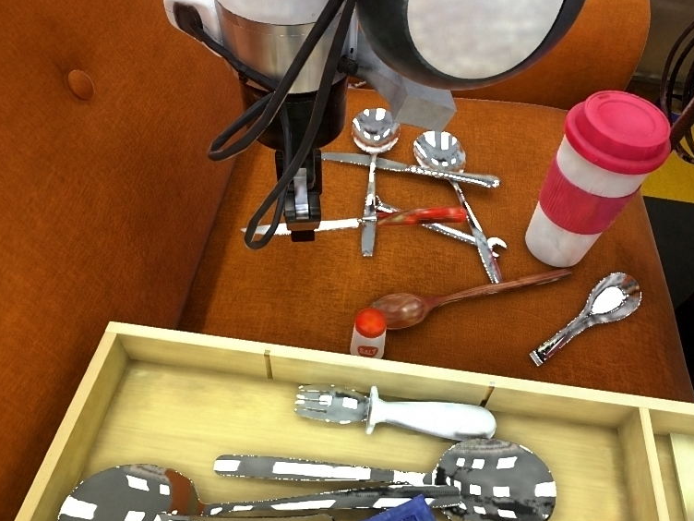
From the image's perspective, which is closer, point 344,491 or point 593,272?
point 344,491

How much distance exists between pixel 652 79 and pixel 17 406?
167.1 centimetres

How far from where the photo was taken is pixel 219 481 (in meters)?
0.36

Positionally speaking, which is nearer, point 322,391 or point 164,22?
point 322,391

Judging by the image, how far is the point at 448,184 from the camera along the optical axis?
2.313ft

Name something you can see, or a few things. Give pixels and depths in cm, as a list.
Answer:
- white handled fork (457, 418): 37.5 cm
- red handled utensil (440, 212): 53.5 cm
- large silver spoon (492, 482): 36.1 cm
- brown wooden spoon (400, 308): 58.3 cm

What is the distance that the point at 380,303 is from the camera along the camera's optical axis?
0.58 m

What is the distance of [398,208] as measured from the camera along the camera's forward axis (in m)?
0.68

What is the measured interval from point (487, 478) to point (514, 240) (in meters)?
0.35

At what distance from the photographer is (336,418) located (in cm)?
37.8

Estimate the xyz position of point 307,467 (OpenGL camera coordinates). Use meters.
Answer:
(-0.024, -0.130, -0.356)

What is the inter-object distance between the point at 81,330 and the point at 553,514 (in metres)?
0.34

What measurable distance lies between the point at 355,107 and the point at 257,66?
0.45 meters

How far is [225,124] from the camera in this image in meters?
0.67

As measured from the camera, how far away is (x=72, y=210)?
0.42 meters

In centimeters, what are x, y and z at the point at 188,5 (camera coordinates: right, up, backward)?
(-10.0, 16.2, -37.2)

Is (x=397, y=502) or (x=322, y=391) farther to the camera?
(x=322, y=391)

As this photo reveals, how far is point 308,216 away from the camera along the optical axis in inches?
17.23
